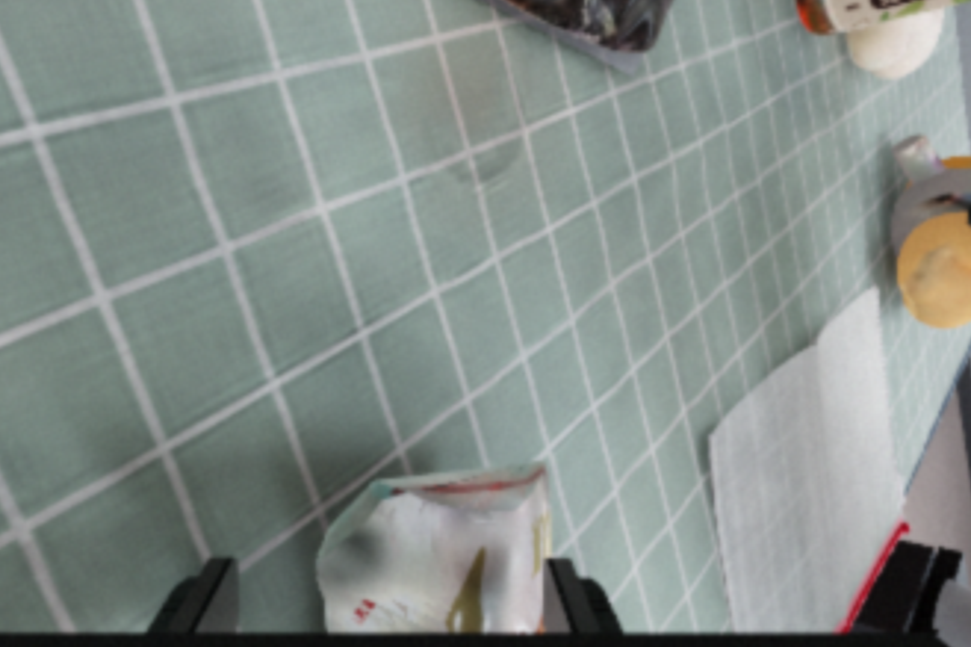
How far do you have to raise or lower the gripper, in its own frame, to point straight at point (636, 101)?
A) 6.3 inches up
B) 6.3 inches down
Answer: A
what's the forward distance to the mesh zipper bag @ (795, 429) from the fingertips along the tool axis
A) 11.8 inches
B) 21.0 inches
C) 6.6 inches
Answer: A
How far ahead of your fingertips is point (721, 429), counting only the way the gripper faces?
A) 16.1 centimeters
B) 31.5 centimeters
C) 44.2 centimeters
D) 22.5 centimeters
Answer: D
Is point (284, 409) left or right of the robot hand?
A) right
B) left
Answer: B
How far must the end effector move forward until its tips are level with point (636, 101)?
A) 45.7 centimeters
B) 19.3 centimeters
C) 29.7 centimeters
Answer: B
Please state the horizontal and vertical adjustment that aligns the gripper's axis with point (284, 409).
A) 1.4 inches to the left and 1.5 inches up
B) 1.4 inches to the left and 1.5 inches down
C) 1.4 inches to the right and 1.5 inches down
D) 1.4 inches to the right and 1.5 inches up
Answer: A
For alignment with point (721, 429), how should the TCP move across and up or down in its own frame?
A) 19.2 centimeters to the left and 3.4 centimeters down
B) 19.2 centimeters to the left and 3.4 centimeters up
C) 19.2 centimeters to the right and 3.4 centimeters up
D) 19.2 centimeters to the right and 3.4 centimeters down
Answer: D
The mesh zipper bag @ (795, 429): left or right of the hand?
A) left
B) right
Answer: B
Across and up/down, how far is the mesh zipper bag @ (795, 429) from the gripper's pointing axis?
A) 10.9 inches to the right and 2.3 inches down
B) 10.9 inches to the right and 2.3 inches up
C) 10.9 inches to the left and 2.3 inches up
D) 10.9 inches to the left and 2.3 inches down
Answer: A
